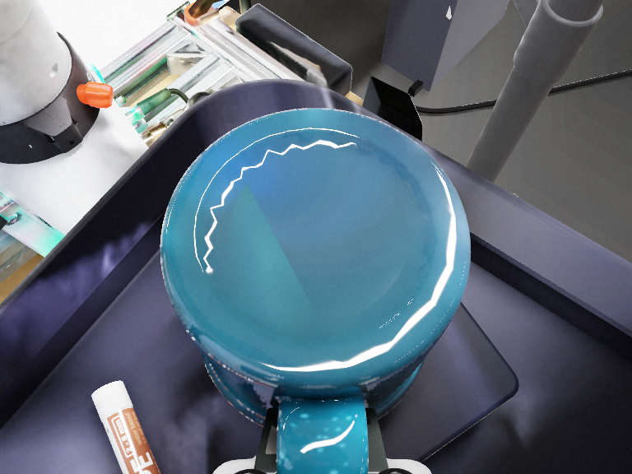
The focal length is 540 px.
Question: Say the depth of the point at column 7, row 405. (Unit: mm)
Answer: roughly 310 mm

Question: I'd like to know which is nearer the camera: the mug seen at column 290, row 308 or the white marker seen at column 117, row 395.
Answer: the mug

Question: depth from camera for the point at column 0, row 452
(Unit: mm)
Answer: roughly 310 mm

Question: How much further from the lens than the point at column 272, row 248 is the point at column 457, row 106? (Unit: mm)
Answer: roughly 1452 mm

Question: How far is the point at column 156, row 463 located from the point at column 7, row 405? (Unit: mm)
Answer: roughly 94 mm

